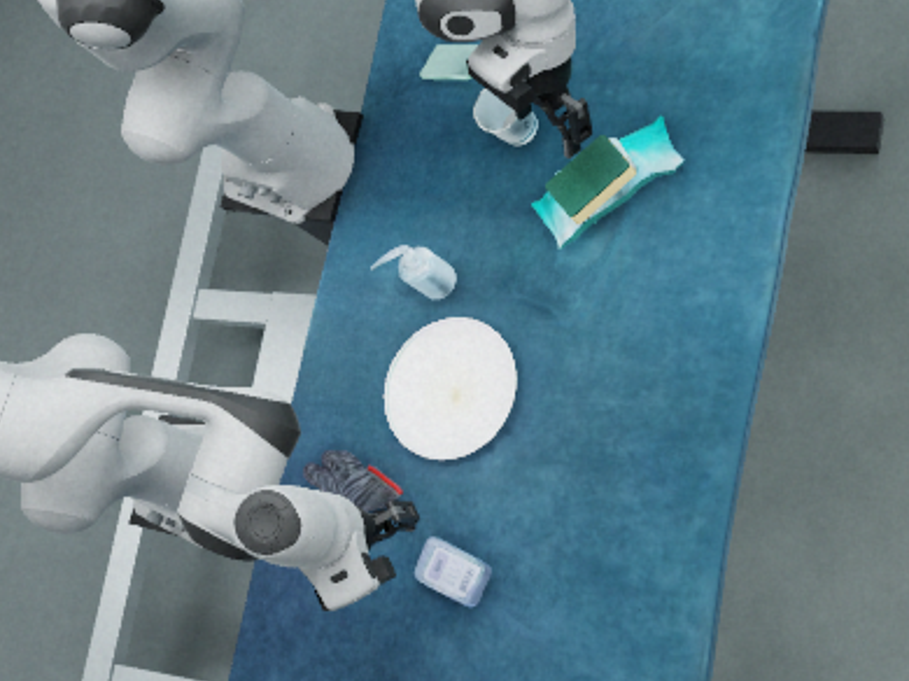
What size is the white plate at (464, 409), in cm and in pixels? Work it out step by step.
Physical size: about 20.0 cm
Edges: (398, 439), (500, 337)
Size in the image = sqrt((500 - 398)^2 + (439 - 337)^2) = 144 px
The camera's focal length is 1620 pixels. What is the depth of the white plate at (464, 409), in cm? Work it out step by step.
Distance = focal length * physical size / size in the image = 1620 * 20.0 / 144 = 225.0 cm
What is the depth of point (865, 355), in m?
2.742
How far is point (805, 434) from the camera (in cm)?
275.4
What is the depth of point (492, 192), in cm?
228.8
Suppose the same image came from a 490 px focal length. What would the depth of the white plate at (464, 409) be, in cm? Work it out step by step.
Distance = focal length * physical size / size in the image = 490 * 20.0 / 144 = 68.1 cm
